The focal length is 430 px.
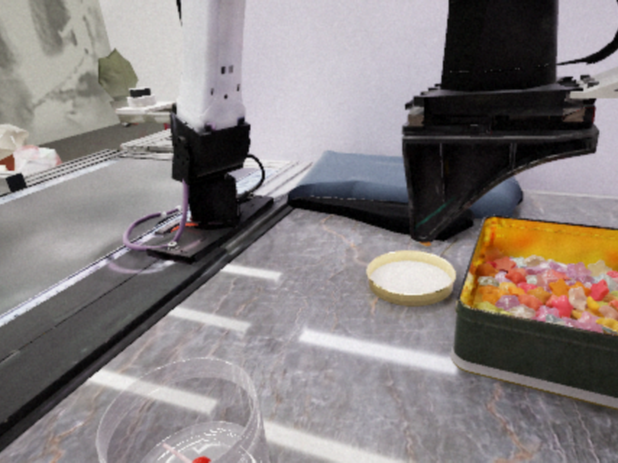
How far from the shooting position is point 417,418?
0.931 feet

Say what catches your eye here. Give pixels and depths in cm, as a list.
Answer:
- blue grey cloth [358,178]: 62.9 cm
- black cloth [400,220]: 53.2 cm

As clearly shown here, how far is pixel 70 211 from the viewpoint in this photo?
2.236 feet

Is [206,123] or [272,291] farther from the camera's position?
[206,123]

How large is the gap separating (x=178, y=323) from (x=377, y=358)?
0.604ft

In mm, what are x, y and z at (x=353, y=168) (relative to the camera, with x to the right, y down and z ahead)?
(71, -99, 682)

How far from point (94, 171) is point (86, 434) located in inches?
27.62

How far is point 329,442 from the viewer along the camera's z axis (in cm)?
27.4

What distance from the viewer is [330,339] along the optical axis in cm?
36.4

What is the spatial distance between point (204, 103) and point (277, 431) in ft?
1.082

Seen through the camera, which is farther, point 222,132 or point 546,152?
point 222,132

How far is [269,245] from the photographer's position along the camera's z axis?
1.751 feet

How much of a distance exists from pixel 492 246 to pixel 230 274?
27.9 centimetres

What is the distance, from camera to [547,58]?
0.231 meters

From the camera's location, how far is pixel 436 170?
0.278 metres

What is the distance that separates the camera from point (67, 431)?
29.9 centimetres

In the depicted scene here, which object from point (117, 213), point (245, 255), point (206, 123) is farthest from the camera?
point (117, 213)

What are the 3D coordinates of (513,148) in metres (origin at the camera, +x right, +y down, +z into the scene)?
(0.113, -0.046, 0.237)
